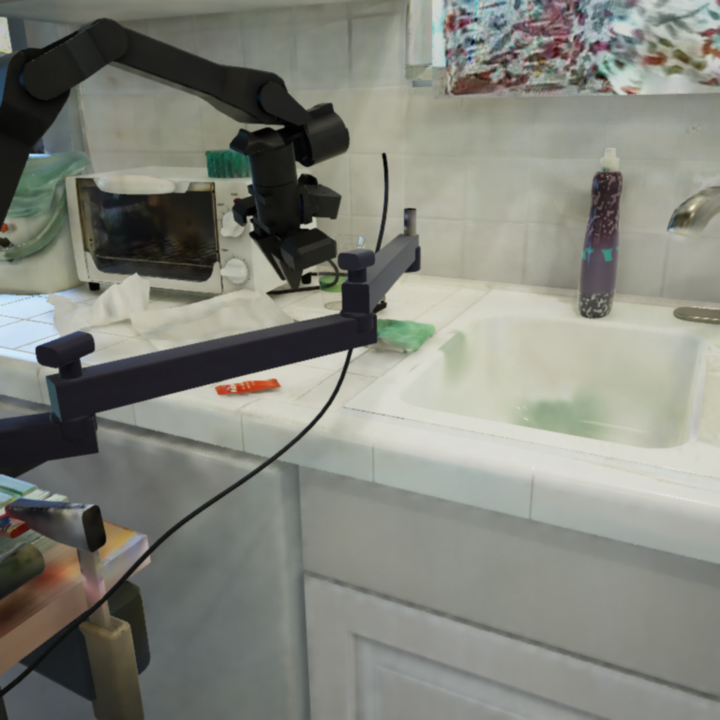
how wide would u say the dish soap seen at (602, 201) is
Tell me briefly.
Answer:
Best guess: 5.0 centimeters.
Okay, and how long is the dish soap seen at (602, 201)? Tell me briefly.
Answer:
24.6 centimeters end to end.
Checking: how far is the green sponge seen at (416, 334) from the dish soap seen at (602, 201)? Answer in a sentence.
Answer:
I'd say 33.7 centimeters.
